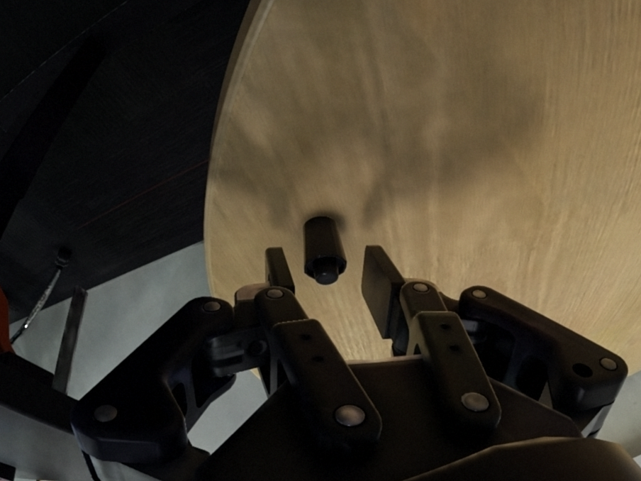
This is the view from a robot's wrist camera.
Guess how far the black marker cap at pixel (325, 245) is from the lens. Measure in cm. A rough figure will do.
18 cm
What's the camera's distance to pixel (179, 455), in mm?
75 mm
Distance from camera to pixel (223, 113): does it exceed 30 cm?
Nope
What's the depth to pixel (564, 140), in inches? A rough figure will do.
7 in
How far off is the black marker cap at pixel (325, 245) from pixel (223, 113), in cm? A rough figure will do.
7 cm
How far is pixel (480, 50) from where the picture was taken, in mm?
133 mm
